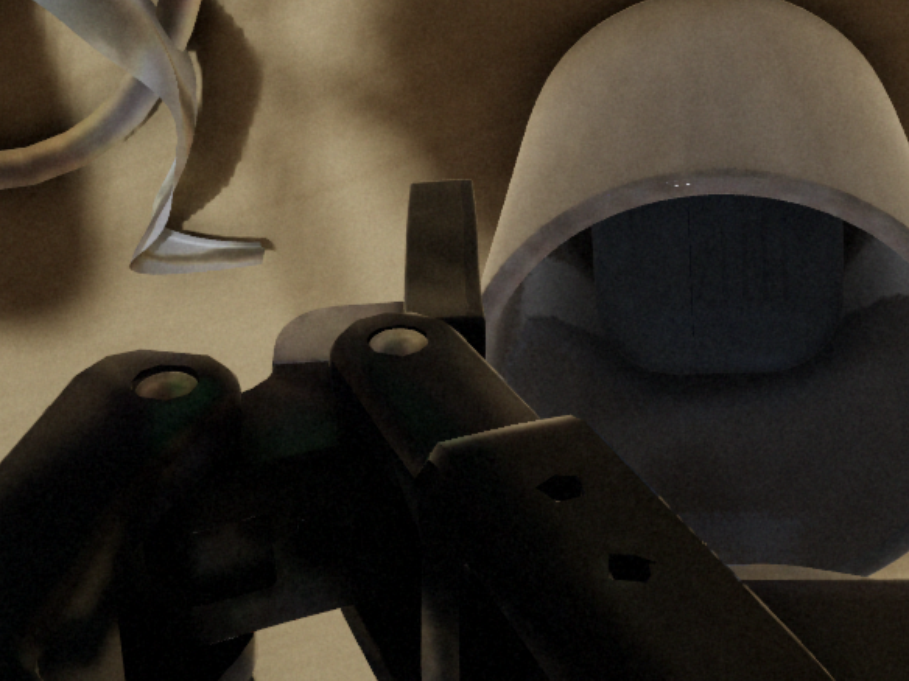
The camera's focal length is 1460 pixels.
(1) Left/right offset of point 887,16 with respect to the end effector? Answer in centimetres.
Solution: Should be 5.3 centimetres to the right.
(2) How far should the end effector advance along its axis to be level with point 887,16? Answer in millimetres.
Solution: 104 millimetres more.
